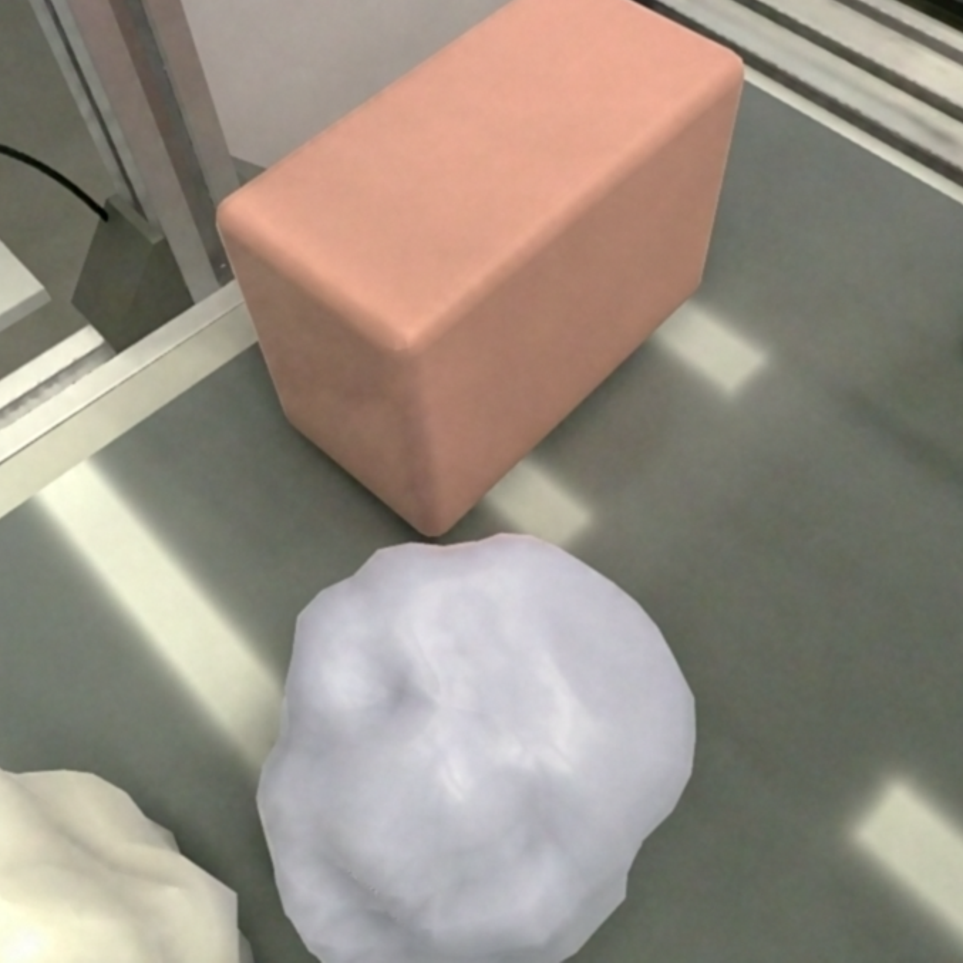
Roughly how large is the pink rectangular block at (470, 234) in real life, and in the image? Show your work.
True size ≈ 15.0 cm
Edges: (285, 413), (685, 27)
Size in the image = √((685 - 285)² + (413 - 27)²) = 556 px
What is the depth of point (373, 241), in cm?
22.5
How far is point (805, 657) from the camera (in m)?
0.27
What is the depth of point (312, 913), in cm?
18.9
